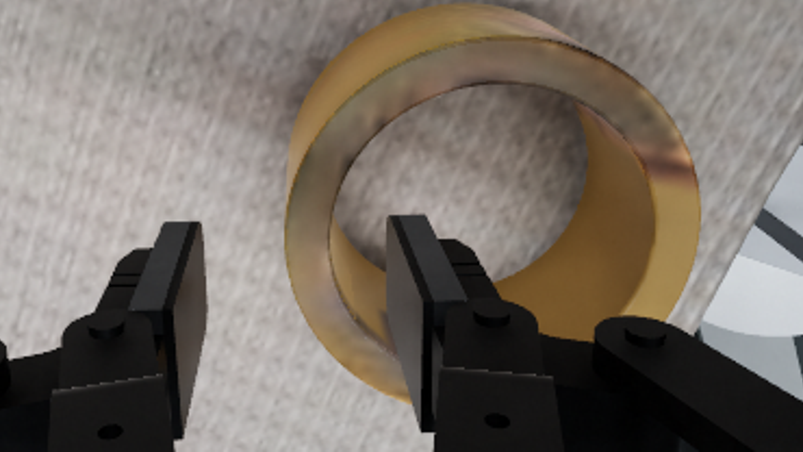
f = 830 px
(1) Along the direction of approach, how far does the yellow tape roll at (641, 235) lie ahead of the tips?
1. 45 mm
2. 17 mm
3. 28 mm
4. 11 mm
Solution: 1
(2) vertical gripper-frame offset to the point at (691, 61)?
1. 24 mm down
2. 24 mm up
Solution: 2
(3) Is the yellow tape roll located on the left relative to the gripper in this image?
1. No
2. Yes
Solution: 1
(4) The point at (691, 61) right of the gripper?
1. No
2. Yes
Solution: 2
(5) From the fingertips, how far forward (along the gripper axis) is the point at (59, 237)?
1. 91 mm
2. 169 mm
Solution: 1
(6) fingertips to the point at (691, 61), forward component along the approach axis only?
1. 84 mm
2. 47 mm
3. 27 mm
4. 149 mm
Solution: 1
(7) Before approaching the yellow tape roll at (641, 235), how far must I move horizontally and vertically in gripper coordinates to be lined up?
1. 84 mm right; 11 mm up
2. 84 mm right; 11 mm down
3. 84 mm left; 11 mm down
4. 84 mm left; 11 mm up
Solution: 2
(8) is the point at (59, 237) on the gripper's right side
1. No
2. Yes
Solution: 1
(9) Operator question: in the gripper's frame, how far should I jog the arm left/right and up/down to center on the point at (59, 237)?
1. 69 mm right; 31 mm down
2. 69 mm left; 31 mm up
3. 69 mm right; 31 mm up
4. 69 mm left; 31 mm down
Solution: 4
